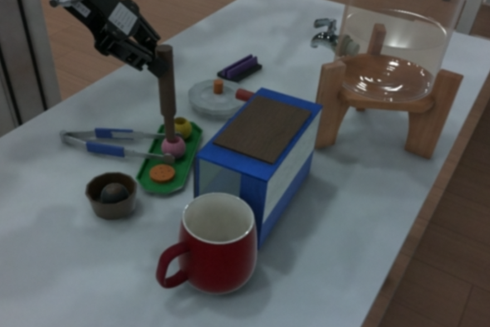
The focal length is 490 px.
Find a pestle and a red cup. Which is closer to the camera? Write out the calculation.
Pestle: at (168, 115), depth ≈ 57.6 cm
Red cup: at (202, 252), depth ≈ 51.2 cm
Comparison: 51.2 < 57.6
Closer to the camera: red cup
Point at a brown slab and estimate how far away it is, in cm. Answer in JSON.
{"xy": [258, 123], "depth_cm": 60.8}
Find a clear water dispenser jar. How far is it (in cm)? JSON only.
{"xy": [386, 59], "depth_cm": 64.1}
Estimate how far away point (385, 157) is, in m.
0.761
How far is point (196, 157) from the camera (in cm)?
56.7
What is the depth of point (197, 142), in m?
0.761
